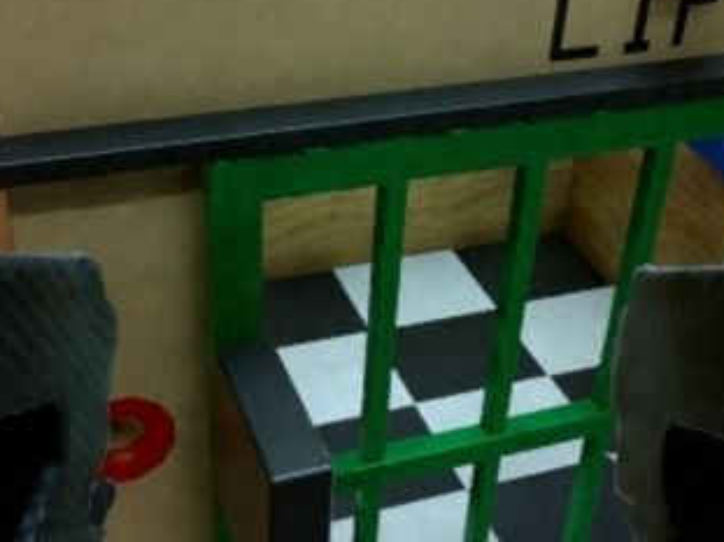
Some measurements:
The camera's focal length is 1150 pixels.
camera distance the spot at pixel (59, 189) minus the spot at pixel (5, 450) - 9.1 cm
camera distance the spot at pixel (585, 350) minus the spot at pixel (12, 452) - 28.5 cm
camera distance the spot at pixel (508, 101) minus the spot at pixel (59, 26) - 2.3 cm
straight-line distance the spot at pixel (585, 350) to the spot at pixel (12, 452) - 30.0 cm
